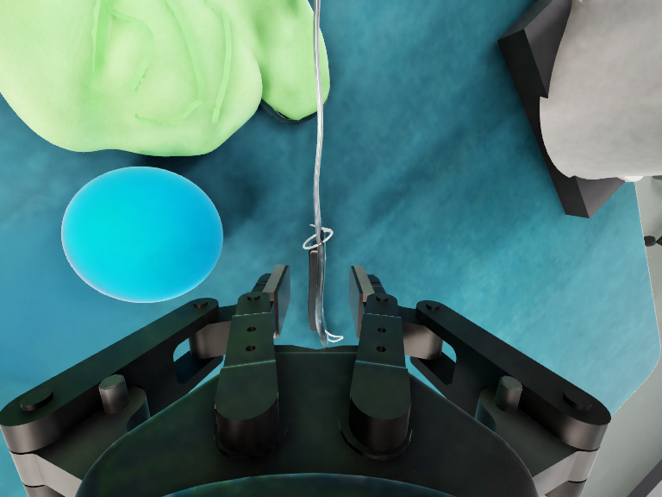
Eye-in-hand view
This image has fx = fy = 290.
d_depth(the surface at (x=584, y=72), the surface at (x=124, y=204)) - 7 centimeters
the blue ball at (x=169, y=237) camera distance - 11 centimeters
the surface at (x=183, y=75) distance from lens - 11 centimeters
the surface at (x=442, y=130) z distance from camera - 20 centimeters
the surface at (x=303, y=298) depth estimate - 21 centimeters
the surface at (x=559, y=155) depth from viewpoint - 22 centimeters
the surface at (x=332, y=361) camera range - 8 centimeters
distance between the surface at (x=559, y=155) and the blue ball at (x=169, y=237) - 27 centimeters
